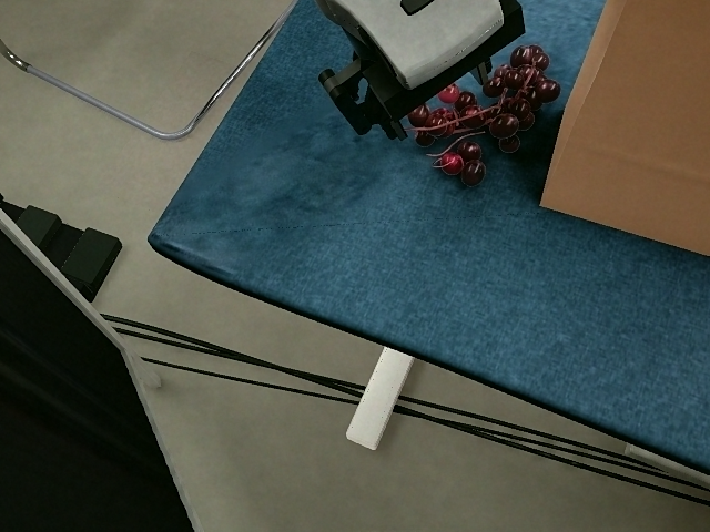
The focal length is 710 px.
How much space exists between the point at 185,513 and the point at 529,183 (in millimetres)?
672

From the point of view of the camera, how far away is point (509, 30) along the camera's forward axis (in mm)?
394

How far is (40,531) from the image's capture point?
1.543 feet

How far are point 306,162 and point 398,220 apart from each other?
0.095 meters

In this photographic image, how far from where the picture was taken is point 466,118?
0.556m

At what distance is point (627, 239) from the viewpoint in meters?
0.554

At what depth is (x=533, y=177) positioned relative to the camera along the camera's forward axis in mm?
582

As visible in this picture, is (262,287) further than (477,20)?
Yes

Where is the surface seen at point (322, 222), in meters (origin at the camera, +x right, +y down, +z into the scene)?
(-0.026, -0.035, 0.569)

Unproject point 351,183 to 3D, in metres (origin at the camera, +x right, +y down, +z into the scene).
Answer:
(-0.003, -0.068, 0.585)

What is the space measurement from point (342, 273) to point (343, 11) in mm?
222

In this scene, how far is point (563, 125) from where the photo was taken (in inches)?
23.08

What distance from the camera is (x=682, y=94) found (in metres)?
0.418

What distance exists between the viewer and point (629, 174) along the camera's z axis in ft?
1.631

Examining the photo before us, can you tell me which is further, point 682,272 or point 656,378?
point 682,272

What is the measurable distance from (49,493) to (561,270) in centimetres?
41.8
